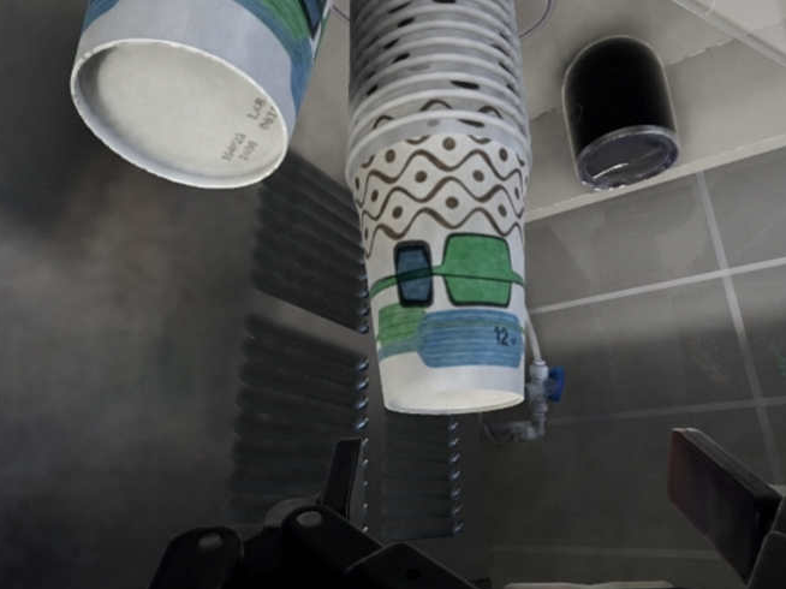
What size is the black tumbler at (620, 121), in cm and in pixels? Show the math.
Physical span ≈ 12.6 cm
Edges: (602, 38), (634, 183)
Apparent span = sqrt((634 - 602)^2 + (183 - 38)^2) = 148 px
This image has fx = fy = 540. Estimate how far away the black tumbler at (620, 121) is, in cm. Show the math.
Depth = focal length * physical span / apparent span = 540 * 12.6 / 148 = 46.0 cm
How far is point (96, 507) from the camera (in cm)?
17.6
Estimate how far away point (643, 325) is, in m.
0.46
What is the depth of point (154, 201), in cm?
22.0
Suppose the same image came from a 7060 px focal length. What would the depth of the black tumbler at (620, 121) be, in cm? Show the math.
Depth = focal length * physical span / apparent span = 7060 * 12.6 / 148 = 601.1 cm
